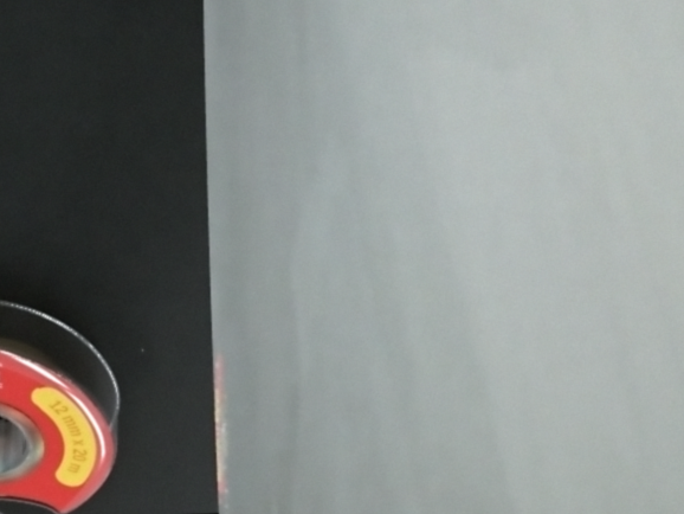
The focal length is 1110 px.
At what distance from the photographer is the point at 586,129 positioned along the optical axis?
85 mm

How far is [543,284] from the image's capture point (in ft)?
0.266

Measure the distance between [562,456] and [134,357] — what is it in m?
0.208

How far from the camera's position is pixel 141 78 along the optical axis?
0.726 feet

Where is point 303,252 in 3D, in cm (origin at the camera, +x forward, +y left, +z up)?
(9.5, 0.3, 0.0)

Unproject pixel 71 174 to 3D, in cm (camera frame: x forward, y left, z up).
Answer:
(23.6, 5.8, 1.8)

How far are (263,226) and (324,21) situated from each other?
0.019 metres

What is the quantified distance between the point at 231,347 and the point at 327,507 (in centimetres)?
2.3

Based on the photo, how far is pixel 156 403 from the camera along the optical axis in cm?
28.4

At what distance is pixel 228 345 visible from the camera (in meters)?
0.104

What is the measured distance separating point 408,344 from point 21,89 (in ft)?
0.521

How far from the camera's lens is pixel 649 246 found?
80 millimetres

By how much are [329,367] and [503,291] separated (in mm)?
16

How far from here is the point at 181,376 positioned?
0.913 feet

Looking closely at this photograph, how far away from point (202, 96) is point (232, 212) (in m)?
0.122

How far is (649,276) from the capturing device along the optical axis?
0.261 ft

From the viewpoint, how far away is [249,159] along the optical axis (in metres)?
0.105

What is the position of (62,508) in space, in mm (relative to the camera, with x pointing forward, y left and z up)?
(286, 72, -65)
